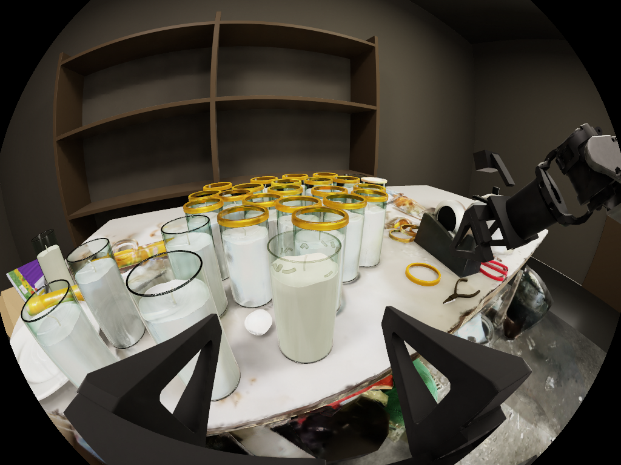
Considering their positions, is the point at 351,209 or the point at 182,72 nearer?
the point at 351,209

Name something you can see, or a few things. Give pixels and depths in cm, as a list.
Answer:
- clear glass candle jar (312, 268): 17.6 cm
- gold ring (411, 278): 37.8 cm
- plain candle jar (64, 270): 26.0 cm

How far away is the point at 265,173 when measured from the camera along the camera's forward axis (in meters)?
1.547

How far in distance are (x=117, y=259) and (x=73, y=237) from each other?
118.9 centimetres

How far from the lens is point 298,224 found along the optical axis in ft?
0.847

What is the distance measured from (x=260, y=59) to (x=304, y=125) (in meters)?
0.609

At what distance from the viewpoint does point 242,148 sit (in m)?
1.416

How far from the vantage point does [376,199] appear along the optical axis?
0.375 meters

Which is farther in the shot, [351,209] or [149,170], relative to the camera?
[149,170]

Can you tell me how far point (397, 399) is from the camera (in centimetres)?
59.2

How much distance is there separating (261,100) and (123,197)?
1.091 metres

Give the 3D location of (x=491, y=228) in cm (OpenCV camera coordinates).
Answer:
(29.2, -0.6, 27.2)

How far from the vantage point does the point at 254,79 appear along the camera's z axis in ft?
4.096

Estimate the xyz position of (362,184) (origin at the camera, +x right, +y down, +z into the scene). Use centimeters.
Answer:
(12.1, -11.2, 49.6)

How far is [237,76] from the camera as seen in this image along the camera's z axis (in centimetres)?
119.6

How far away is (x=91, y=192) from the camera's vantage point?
1.034m

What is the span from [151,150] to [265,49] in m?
1.067

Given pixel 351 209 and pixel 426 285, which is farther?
pixel 426 285
